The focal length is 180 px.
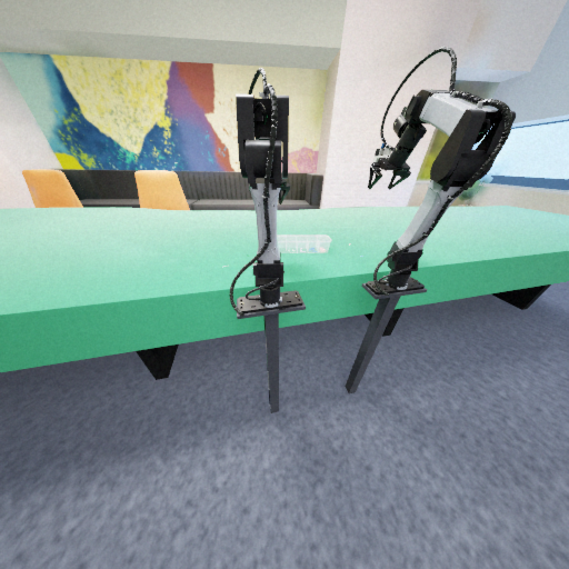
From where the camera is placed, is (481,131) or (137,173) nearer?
(481,131)

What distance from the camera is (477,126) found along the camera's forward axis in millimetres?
364

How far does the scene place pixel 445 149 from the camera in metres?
0.41

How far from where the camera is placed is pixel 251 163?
0.34 m

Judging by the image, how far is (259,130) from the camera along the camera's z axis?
35.2 centimetres

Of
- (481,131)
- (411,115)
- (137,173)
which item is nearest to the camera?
(481,131)

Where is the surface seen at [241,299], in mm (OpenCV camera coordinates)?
(-135, 47, 574)

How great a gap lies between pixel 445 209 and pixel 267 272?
0.49 metres

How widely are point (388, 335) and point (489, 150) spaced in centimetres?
130.2

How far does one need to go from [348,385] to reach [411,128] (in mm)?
1166

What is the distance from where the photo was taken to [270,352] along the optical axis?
684mm

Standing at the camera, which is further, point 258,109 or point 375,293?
point 375,293

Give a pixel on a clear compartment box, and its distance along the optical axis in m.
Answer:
(307,242), 0.876 m

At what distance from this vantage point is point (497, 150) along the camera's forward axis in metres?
0.36

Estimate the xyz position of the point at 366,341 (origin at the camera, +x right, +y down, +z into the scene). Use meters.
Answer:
(0.376, 0.263, 0.834)

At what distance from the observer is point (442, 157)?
0.42 metres

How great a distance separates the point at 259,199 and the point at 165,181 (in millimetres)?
1869

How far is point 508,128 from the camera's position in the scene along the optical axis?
1.142 ft
